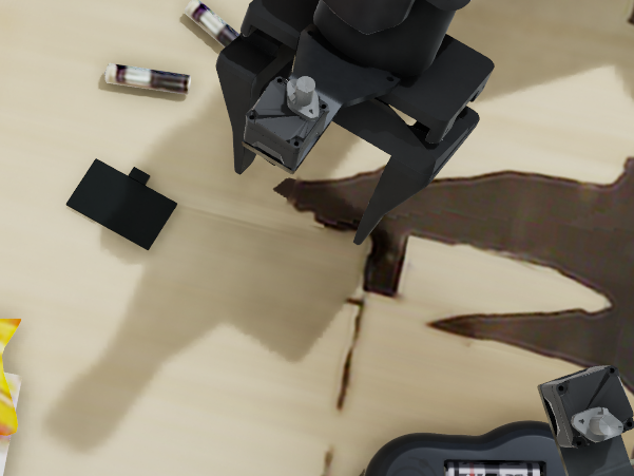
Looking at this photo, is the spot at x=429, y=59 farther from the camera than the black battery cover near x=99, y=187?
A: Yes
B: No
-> B: No
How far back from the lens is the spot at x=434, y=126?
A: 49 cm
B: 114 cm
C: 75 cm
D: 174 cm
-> C: 75 cm
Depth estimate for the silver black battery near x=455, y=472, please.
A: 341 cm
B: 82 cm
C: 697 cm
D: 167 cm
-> B: 82 cm
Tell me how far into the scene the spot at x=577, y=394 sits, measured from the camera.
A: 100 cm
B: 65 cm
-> B: 65 cm
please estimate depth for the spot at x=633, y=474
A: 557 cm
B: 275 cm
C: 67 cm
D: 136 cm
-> C: 67 cm
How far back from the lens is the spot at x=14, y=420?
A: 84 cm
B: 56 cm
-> A: 84 cm
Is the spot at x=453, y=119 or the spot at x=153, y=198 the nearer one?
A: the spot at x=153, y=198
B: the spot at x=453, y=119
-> B: the spot at x=453, y=119
